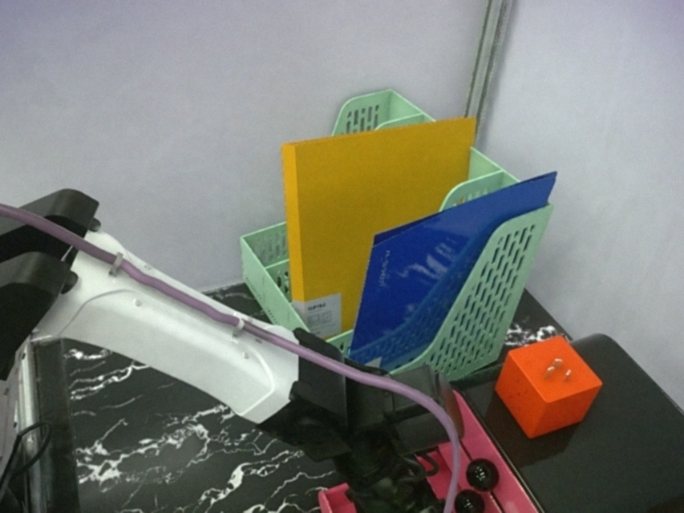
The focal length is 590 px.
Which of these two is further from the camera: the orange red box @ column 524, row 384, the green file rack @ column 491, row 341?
the green file rack
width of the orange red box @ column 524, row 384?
8.1 cm
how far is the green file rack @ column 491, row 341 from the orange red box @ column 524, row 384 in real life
27.2 cm
